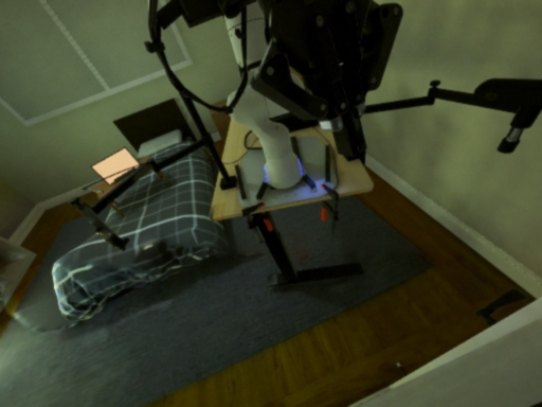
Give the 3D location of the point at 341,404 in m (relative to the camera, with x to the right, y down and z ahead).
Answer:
(0.350, 0.998, 1.051)

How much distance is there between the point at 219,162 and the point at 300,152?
40.2 centimetres

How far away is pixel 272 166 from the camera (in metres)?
0.83

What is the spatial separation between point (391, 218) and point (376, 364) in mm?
1010

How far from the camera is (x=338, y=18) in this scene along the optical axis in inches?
5.79

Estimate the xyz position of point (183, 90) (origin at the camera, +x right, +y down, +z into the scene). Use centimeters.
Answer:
(-9.1, -11.8, 22.0)

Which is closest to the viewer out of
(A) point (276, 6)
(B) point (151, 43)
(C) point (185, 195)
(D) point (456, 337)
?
(A) point (276, 6)

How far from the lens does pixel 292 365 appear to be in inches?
47.48

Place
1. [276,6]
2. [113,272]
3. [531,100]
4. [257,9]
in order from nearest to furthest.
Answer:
[276,6] < [531,100] < [257,9] < [113,272]

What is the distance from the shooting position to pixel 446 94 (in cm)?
67.4

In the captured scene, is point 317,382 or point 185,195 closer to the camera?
point 317,382

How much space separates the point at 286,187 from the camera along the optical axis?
0.87m

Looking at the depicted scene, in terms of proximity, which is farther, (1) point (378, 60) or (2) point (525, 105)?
(2) point (525, 105)

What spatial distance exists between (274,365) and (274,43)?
4.941 feet

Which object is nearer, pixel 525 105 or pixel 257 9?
pixel 525 105

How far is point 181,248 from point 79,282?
67.6cm

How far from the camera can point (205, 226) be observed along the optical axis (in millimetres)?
1705

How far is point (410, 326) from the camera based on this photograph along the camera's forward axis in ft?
3.91

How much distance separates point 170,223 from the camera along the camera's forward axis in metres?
1.72

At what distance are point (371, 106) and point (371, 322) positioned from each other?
118.5 cm

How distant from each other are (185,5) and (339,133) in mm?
171

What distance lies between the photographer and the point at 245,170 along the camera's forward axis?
41.92 inches

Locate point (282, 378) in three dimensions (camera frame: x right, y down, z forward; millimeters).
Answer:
(62, 976, 1176)
